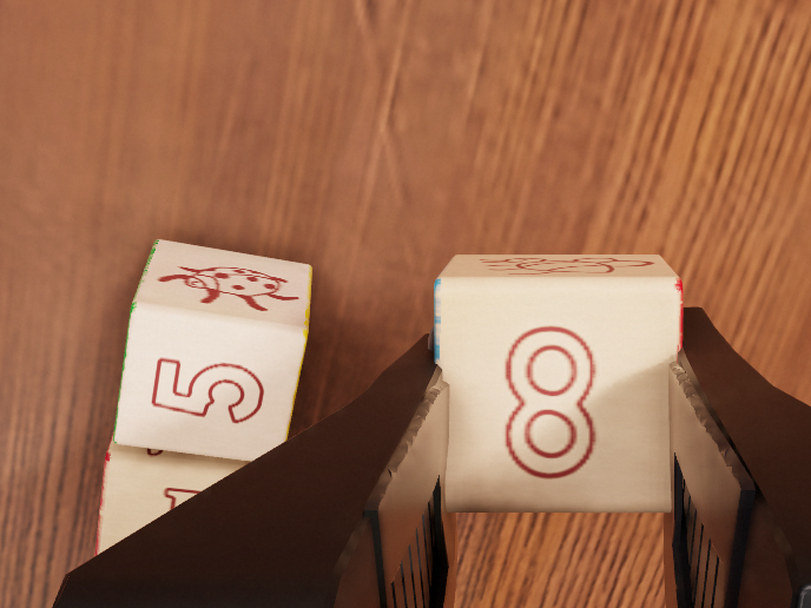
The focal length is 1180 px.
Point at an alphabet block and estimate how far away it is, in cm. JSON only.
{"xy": [526, 343], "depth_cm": 14.4}
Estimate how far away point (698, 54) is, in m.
0.229
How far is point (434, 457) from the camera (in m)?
0.132
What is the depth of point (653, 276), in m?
0.145
